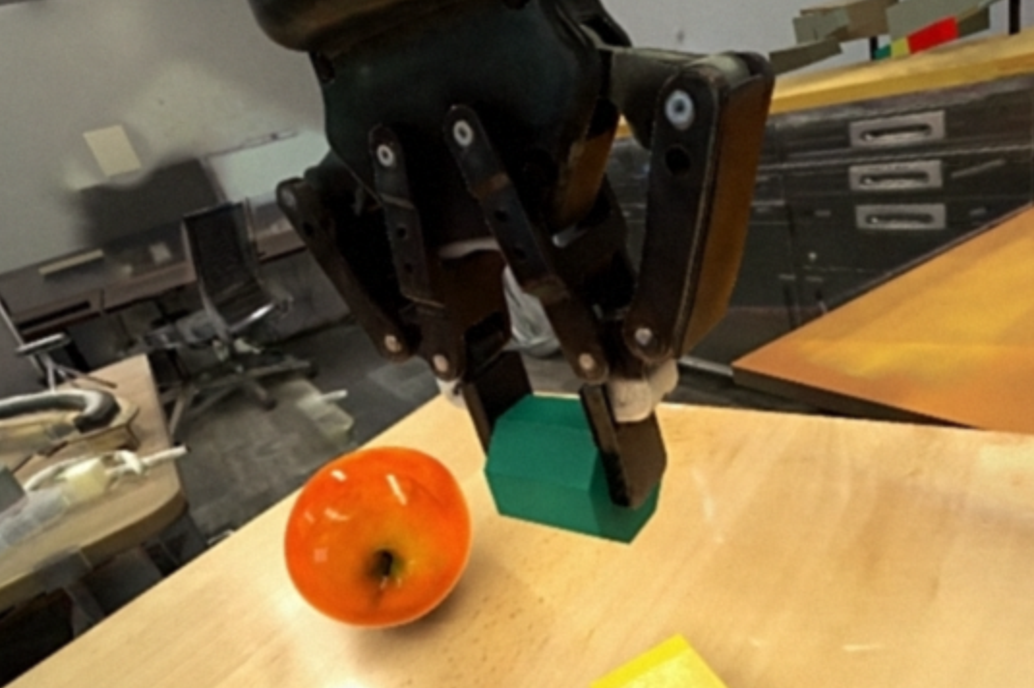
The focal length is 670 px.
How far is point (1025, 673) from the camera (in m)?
0.204
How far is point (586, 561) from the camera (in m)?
0.305
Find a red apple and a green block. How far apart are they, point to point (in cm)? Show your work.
Red apple: at (343, 547), depth ≈ 26.0 cm
Green block: at (547, 462), depth ≈ 17.9 cm
Difference in the image plane ≈ 9.3 cm
Depth difference = 26.0 − 17.9 = 8.1 cm
Straight-line distance = √(difference in the image plane² + depth difference²) = √(9.3² + 8.1²) = 12.3 cm
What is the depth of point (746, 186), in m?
0.137
